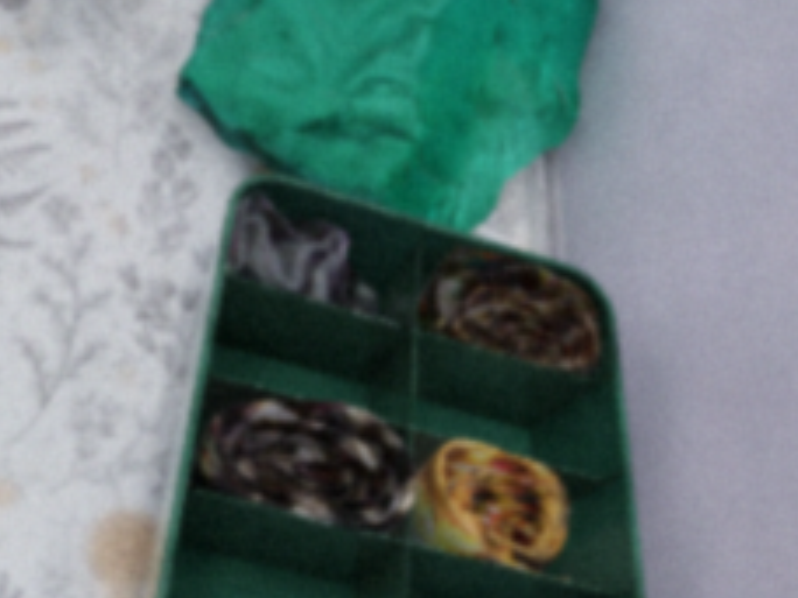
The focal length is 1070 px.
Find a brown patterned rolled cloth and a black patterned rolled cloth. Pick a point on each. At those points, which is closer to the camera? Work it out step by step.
Brown patterned rolled cloth: at (547, 326), depth ≈ 62.6 cm
Black patterned rolled cloth: at (330, 466), depth ≈ 51.3 cm
Depths: 51.3 < 62.6
Closer: black patterned rolled cloth
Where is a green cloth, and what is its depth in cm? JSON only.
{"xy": [369, 8], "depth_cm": 75.4}
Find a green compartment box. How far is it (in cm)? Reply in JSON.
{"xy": [257, 568], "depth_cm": 54.3}
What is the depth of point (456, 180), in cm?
71.2
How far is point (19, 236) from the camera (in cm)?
61.3
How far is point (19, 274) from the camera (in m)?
0.599
